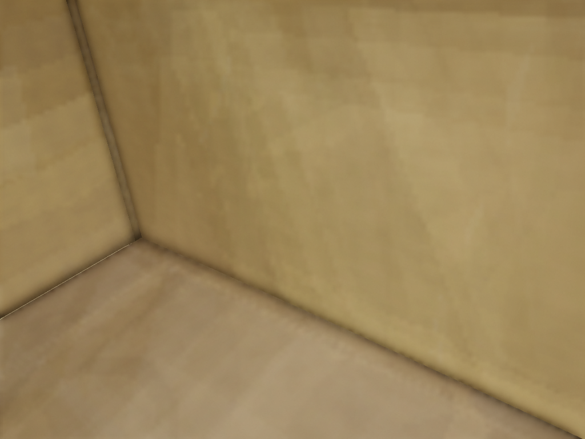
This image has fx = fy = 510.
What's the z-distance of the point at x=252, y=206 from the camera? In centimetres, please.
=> 11.7 cm
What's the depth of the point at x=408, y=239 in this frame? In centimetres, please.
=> 9.3 cm
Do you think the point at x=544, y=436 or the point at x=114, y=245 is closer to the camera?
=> The point at x=544, y=436
